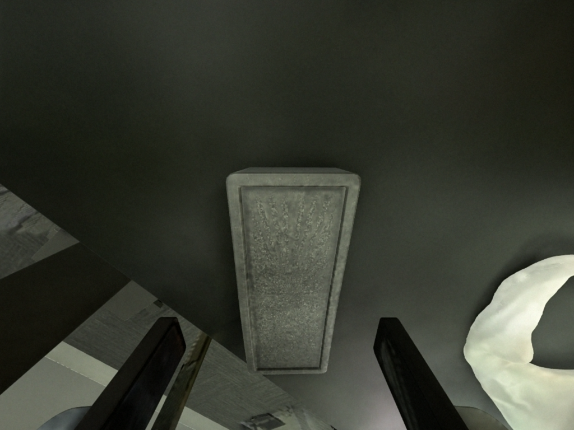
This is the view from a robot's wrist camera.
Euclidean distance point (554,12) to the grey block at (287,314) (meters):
0.167
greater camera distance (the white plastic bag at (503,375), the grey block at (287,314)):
white plastic bag
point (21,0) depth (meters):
0.069
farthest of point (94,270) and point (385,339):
point (94,270)
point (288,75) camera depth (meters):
0.077
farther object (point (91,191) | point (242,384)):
point (242,384)
